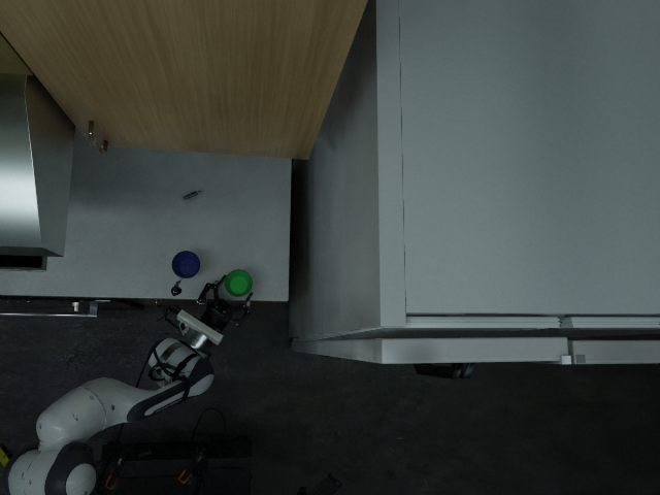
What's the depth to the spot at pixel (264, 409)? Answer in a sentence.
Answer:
The distance between the lens and the spot at pixel (264, 409) is 7.9 ft.
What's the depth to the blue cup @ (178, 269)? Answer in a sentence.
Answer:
The distance between the lens and the blue cup @ (178, 269) is 5.2 ft.
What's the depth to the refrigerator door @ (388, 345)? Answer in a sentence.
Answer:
The distance between the lens and the refrigerator door @ (388, 345) is 2.6 ft.
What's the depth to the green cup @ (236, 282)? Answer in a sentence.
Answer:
The distance between the lens and the green cup @ (236, 282) is 5.2 ft.
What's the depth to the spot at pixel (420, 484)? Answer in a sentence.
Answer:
The distance between the lens and the spot at pixel (420, 484) is 8.1 ft.
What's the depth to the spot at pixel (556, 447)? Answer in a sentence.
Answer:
The distance between the lens and the spot at pixel (556, 447) is 8.5 ft.
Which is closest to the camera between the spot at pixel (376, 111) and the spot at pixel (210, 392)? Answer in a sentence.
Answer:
The spot at pixel (376, 111) and the spot at pixel (210, 392) differ in depth, and the closer of them is the spot at pixel (376, 111).
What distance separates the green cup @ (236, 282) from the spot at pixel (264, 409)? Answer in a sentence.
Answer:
The straight-line distance between the green cup @ (236, 282) and the spot at pixel (264, 409) is 3.3 ft.
